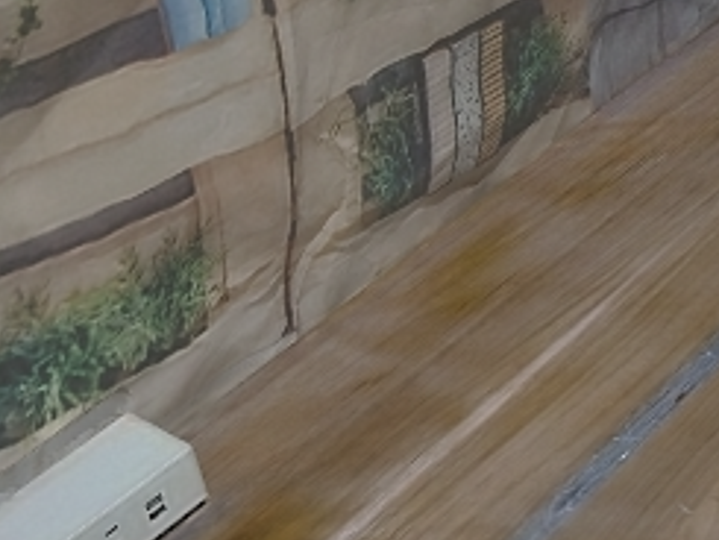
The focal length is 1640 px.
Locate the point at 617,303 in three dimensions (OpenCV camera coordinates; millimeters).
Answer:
(185, 24, 1177)

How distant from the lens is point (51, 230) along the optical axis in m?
1.006

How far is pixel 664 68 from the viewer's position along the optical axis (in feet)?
4.745

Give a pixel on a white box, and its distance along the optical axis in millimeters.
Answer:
[130,482], 1037 millimeters

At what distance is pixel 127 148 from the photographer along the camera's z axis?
3.351ft

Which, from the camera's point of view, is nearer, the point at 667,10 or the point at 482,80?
the point at 482,80

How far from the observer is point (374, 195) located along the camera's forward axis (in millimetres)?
1207

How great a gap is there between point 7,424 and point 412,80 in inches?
15.17

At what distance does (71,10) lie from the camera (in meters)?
0.957

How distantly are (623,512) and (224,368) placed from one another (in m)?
0.320

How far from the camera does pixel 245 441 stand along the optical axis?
112.6 centimetres

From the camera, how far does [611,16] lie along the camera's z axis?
1.399 m

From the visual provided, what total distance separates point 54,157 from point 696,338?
1.485 ft

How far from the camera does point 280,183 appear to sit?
1.109m

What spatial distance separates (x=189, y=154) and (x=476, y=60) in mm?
290

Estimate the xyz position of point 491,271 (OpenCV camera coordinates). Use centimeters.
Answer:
(10.0, 0.1, 123.9)
